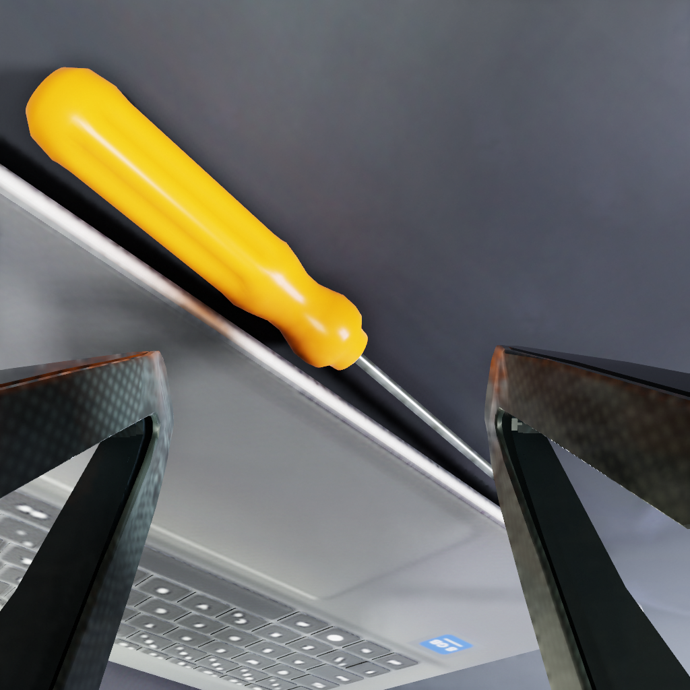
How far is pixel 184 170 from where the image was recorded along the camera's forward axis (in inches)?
3.92

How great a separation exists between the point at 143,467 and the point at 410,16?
92 millimetres

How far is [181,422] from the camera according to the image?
0.127 m

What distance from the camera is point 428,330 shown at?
0.136m

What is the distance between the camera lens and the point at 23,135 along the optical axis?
0.110 metres

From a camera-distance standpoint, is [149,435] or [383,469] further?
[383,469]

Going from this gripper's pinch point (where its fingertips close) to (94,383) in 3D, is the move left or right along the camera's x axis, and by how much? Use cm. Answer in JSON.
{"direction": "left", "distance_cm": 2.6}

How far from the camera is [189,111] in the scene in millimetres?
104

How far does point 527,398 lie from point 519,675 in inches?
12.11

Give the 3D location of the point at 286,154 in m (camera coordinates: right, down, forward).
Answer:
(-0.013, -0.043, 0.109)

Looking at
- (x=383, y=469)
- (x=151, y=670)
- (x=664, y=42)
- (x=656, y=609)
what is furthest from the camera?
(x=151, y=670)

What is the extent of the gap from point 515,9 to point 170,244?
8.1 centimetres

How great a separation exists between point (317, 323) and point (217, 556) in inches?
4.19

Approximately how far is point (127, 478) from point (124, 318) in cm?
4.9

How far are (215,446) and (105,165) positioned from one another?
75 millimetres

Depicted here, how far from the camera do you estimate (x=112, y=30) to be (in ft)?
0.315

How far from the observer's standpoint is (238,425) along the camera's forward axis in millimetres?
127

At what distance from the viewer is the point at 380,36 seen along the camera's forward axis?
0.308ft

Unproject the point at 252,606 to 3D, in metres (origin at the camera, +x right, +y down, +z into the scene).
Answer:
(-0.038, 0.107, 0.198)

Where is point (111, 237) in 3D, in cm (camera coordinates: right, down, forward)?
(-6.0, -2.8, 12.4)

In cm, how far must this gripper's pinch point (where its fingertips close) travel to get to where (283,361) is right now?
3.9

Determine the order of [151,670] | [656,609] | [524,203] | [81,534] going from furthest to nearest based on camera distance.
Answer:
[151,670] → [656,609] → [524,203] → [81,534]

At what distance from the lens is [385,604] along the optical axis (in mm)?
191

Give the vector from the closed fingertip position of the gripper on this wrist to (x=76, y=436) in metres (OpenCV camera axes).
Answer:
(-0.026, 0.001, -0.031)

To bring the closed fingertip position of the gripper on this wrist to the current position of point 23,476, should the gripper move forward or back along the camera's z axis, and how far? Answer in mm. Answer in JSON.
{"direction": "back", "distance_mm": 38}

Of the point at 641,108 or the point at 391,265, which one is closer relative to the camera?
the point at 641,108

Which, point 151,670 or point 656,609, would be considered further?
point 151,670
